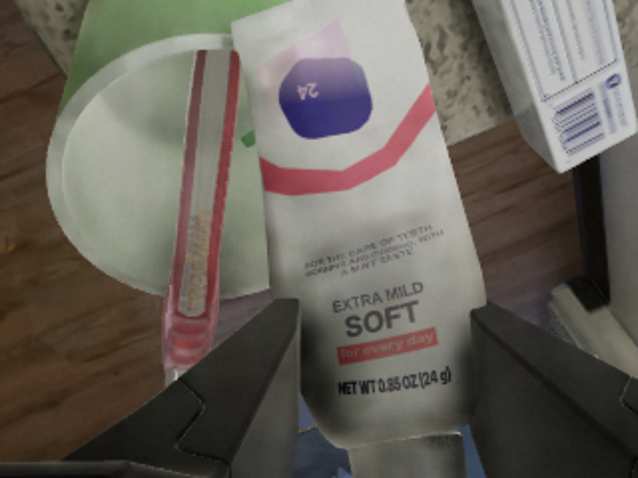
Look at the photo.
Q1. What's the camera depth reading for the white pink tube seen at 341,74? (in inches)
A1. Around 4.7 inches.

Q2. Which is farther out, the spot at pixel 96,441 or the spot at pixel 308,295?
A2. The spot at pixel 308,295 is deeper.

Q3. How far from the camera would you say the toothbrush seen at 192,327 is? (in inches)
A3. Close to 6.5 inches.

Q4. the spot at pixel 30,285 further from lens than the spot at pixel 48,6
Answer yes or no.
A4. yes

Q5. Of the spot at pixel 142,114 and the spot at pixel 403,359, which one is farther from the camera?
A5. Looks like the spot at pixel 142,114.

